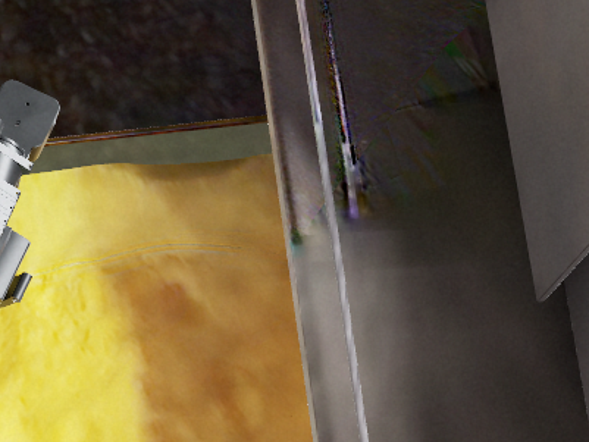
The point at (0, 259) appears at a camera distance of 7.1 ft.
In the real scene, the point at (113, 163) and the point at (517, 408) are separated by 1.3 ft, point to point.
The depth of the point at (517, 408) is 7.2 ft.
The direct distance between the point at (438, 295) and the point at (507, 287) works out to 0.2 ft.
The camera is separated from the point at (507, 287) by 7.3 ft.
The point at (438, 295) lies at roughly 7.3 ft from the camera.
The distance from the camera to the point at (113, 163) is 7.8 ft.
